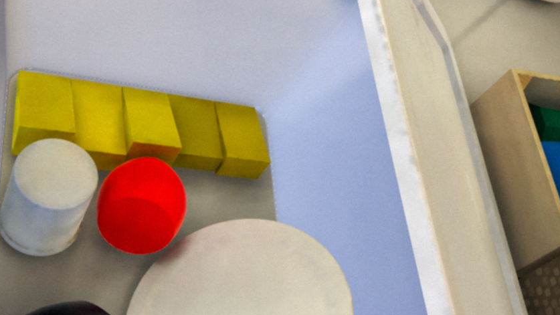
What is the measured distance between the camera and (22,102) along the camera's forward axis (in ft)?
1.330

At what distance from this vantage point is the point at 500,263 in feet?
1.605

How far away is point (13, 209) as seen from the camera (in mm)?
366

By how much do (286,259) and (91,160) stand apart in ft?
0.353

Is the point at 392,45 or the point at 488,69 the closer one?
the point at 392,45

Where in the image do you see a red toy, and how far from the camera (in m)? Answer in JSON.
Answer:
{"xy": [145, 184], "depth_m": 0.382}

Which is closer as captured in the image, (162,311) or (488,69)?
(162,311)

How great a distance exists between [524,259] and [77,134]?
0.953ft

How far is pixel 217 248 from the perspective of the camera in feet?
1.330

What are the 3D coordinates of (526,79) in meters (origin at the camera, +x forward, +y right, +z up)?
(0.527, 0.171, 0.054)

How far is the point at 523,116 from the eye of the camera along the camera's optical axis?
1.672 ft

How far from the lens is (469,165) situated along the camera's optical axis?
507 mm

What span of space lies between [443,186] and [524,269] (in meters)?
0.136

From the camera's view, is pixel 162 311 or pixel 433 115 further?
pixel 433 115

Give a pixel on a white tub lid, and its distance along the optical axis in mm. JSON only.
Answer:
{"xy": [417, 112], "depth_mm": 405}

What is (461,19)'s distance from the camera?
63.3 cm

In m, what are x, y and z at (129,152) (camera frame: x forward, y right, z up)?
(0.418, -0.080, 0.002)

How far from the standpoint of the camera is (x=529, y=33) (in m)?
0.663

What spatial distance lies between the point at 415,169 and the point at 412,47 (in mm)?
139

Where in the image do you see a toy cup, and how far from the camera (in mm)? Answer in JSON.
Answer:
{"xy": [37, 199], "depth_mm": 351}
